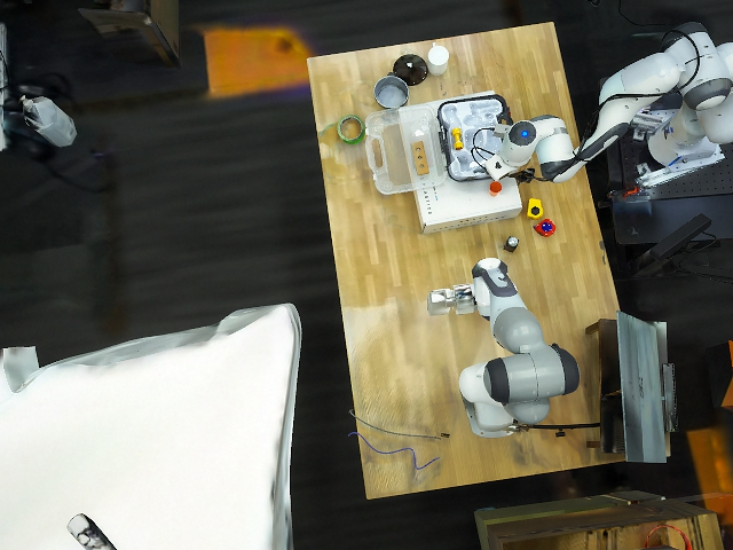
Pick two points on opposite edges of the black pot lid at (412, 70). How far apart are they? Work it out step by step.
Actual size ≈ 12.5 cm
Opposite edges: (399, 57), (423, 81)
Apparent size = √((423 - 399)² + (81 - 57)²) = 34 px
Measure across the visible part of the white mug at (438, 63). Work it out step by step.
Actual size ≈ 10.2 cm
Opposite edges: (438, 45), (438, 75)
Apparent size = 75 - 45 = 30 px
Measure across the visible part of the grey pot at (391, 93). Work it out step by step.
Actual size ≈ 12.3 cm
Opposite edges: (373, 93), (407, 87)
Apparent size = √((407 - 373)² + (93 - 87)²) = 35 px
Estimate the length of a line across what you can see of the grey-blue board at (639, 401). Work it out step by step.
Actual size ≈ 40.2 cm
Opposite edges: (639, 319), (639, 461)
Apparent size = 461 - 319 = 142 px
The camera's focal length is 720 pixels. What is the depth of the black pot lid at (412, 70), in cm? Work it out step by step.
Distance from the camera = focal length · actual size / apparent size = 720 · 12.5 / 34 = 264.7 cm
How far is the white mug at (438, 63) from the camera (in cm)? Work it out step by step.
Distance from the camera = focal length · actual size / apparent size = 720 · 10.2 / 30 = 244.8 cm
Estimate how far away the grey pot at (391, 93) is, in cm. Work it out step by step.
Distance from the camera = focal length · actual size / apparent size = 720 · 12.3 / 35 = 253.0 cm
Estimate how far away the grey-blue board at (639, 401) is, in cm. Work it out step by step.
Distance from the camera = focal length · actual size / apparent size = 720 · 40.2 / 142 = 203.8 cm
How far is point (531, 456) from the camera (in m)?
2.299
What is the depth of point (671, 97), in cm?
247.2
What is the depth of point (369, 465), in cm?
230.5
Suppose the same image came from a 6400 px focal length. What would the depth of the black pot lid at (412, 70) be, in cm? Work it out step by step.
Distance from the camera = focal length · actual size / apparent size = 6400 · 12.5 / 34 = 2352.9 cm
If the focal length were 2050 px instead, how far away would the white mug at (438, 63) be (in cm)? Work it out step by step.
Distance from the camera = focal length · actual size / apparent size = 2050 · 10.2 / 30 = 697.0 cm
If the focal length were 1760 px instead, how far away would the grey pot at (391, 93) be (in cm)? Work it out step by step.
Distance from the camera = focal length · actual size / apparent size = 1760 · 12.3 / 35 = 618.5 cm
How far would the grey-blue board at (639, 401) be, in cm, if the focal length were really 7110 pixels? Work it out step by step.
Distance from the camera = focal length · actual size / apparent size = 7110 · 40.2 / 142 = 2012.8 cm
